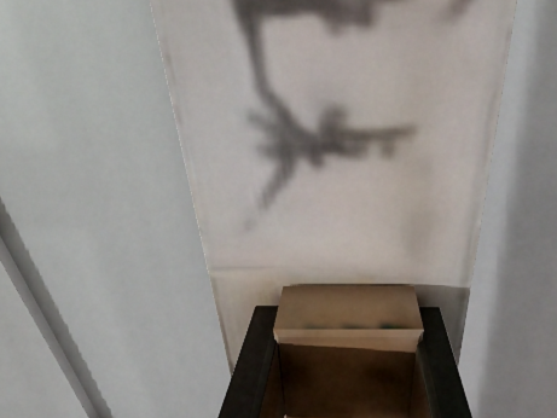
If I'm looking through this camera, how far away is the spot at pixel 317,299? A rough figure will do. Somewhere near 3 inches.
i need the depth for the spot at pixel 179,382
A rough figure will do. 8 inches from the camera.
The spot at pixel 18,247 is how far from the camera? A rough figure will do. Depth: 7 inches.
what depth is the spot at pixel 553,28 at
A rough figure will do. Looks like 4 inches.
